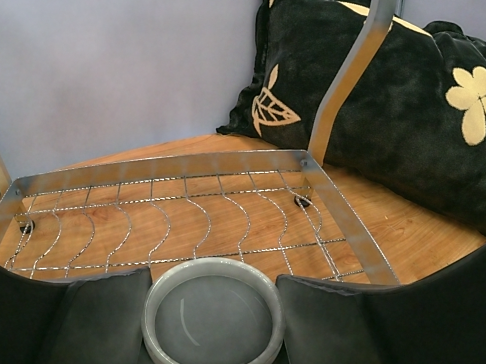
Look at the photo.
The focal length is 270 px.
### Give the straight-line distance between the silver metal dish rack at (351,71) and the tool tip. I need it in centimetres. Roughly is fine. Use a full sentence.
The separation between the fingertips and the silver metal dish rack measures 22 centimetres.

